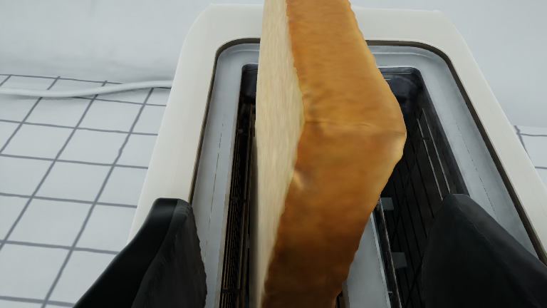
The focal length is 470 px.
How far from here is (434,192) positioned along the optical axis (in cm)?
17.8

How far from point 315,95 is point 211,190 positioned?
71mm

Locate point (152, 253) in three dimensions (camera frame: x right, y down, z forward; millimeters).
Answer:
(-17, 14, 65)

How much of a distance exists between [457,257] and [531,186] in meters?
0.079

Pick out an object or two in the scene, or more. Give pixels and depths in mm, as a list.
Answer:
- white power cord (45, 92): 411 mm

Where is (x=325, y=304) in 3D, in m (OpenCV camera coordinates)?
(0.012, 0.034, 0.107)

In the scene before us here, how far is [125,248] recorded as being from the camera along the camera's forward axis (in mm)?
66

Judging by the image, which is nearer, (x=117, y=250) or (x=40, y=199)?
(x=117, y=250)

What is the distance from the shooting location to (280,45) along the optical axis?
0.346 ft

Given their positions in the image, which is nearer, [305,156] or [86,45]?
[305,156]

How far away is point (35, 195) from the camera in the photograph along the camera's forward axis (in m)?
0.345

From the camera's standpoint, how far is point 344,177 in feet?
0.257

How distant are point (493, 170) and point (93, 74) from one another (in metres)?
0.404

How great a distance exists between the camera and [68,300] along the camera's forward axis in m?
0.285

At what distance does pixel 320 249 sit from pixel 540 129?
39.0 centimetres

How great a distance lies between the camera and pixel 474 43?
394 millimetres

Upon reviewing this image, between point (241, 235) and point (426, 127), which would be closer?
point (241, 235)

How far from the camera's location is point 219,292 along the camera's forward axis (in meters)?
0.115
